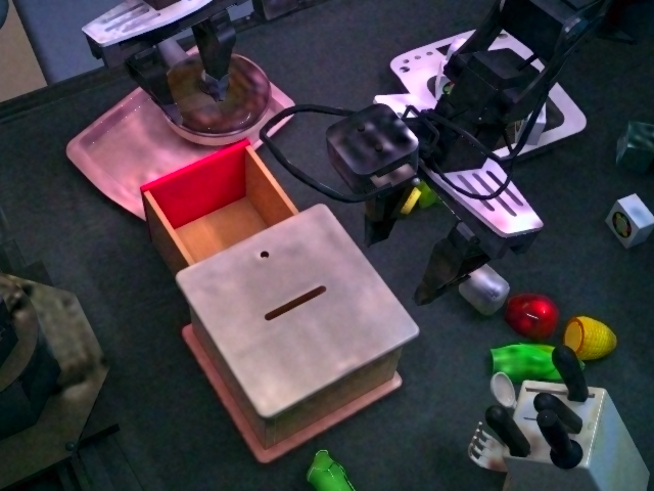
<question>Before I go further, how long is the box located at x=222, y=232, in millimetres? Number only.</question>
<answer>272</answer>
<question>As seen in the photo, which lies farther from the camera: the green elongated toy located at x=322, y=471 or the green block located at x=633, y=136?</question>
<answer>green block</answer>
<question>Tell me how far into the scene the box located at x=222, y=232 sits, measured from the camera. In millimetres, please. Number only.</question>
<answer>900</answer>
